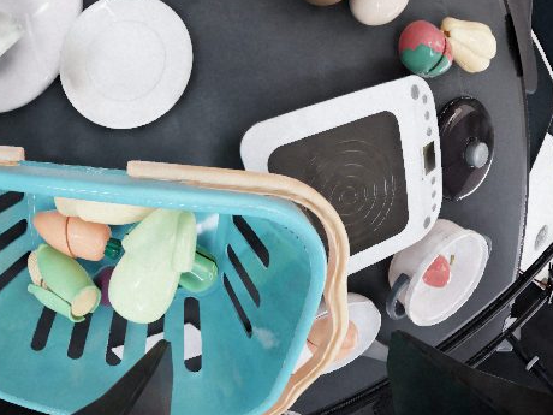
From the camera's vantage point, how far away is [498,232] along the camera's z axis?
0.38 metres

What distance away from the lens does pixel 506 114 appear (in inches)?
12.01

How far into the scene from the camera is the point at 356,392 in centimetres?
43.8

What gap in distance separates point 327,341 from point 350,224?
108 millimetres

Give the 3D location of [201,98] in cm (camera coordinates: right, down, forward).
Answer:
(-5.5, -8.1, 21.5)

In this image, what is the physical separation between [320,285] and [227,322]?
13.1 centimetres

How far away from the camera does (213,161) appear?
0.776 ft

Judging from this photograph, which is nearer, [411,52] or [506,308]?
[411,52]

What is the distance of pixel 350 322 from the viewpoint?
11.77 inches

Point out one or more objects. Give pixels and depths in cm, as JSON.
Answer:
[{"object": "white plate", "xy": [138, 81], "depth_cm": 19.4}, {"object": "toy cabbage", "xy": [153, 276], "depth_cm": 17.6}]

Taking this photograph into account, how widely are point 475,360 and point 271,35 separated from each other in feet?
2.35

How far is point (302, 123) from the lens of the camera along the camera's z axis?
207 millimetres

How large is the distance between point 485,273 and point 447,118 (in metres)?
0.29

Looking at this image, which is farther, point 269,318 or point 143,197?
point 269,318

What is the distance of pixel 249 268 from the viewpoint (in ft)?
0.69

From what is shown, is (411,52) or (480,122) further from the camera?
(480,122)

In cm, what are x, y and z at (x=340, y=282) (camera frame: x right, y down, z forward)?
(3.2, 3.7, 14.8)

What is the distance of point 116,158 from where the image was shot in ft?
0.70
